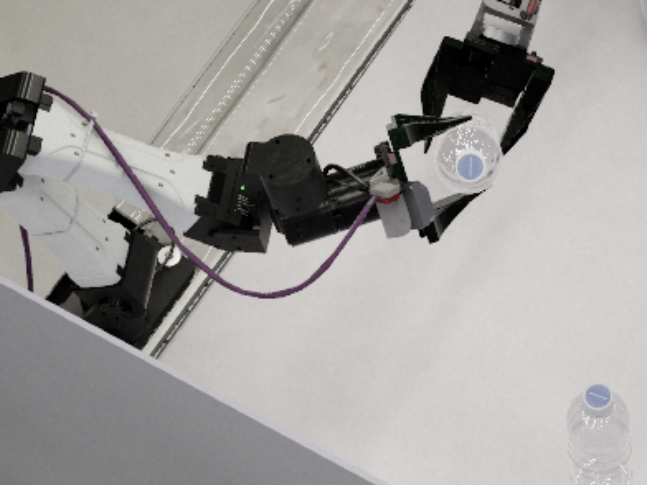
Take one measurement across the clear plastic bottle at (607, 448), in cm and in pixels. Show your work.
Real size ≈ 6.3 cm
Edge pixels: (567, 450), (631, 448)
Size in pixels = √((631 − 567)² + (450 − 448)²) = 64 px
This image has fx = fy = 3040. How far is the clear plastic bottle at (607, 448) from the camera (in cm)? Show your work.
Distance from the camera = focal length × real size / size in pixels = 3040 × 6.3 / 64 = 299.2 cm
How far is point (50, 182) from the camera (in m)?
2.978
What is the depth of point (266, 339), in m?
3.224
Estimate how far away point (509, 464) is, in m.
3.143
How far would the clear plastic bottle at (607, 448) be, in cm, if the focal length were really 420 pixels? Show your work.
Distance from the camera = focal length × real size / size in pixels = 420 × 6.3 / 64 = 41.3 cm
